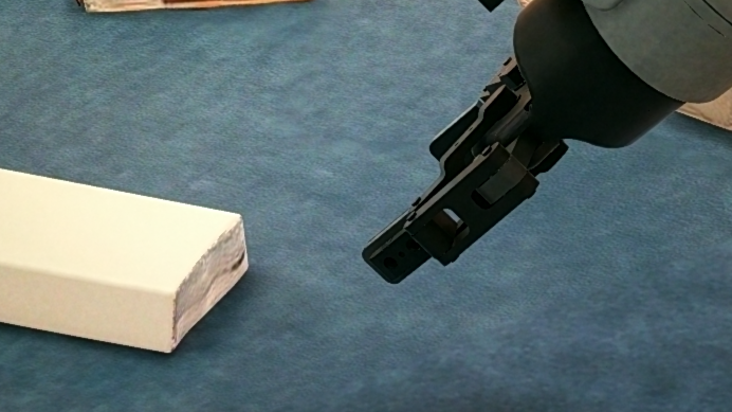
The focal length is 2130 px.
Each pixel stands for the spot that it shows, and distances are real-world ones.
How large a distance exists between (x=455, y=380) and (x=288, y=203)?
0.192 meters

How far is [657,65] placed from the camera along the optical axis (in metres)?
0.850

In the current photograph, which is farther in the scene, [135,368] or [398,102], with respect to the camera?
[398,102]

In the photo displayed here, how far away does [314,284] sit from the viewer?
1.169 meters

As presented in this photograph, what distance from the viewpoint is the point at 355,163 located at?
4.164 ft

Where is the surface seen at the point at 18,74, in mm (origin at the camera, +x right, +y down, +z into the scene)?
(-223, -84, 1374)

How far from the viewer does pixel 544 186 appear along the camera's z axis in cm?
124.0

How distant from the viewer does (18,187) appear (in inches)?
46.72

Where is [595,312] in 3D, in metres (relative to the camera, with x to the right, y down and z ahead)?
(0.122, 0.057, 1.137)

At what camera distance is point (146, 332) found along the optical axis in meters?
1.118

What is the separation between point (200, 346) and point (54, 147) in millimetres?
227

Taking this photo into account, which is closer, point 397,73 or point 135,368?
point 135,368

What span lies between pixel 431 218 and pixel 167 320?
25.7 centimetres

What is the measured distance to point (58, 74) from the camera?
4.500ft

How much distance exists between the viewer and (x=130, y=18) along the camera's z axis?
143.0 cm

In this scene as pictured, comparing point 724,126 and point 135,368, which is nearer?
point 135,368

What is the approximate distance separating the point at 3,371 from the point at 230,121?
0.264 m
